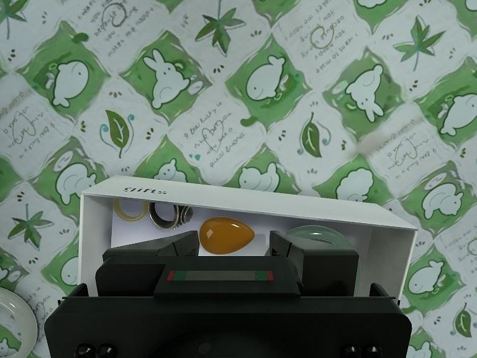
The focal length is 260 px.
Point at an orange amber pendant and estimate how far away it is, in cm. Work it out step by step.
Position in the image: (222, 242)
Edge pixels: (199, 235), (254, 235)
Apparent size = 254 - 199 = 55 px
Real size ≈ 3.8 cm
Distance from the camera = focal length * real size / apparent size = 260 * 3.8 / 55 = 18.0 cm
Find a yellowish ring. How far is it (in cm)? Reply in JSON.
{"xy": [118, 211], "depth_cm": 17.8}
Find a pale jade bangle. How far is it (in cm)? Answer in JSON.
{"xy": [11, 305], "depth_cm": 18.9}
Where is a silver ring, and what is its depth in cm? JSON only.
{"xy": [182, 217], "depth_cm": 17.1}
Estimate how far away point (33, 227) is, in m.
0.191
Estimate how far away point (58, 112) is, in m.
0.178
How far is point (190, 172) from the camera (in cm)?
18.9
